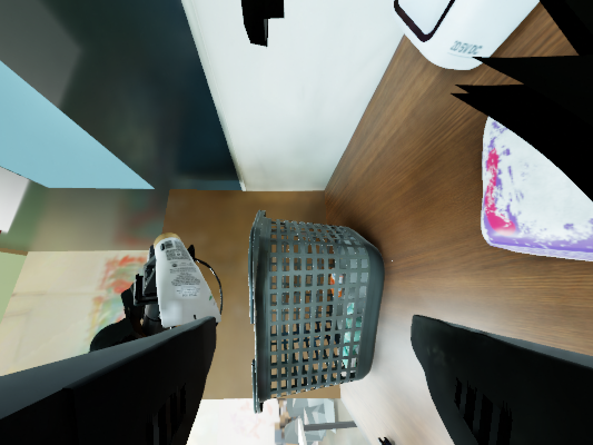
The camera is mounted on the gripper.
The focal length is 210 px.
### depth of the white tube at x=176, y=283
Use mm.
285mm

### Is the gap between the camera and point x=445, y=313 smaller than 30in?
Yes

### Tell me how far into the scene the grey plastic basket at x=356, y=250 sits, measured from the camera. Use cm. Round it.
43cm

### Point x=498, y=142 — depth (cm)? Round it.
18cm

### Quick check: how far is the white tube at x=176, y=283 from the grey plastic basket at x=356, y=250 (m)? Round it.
0.33m

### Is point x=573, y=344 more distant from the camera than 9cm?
Yes

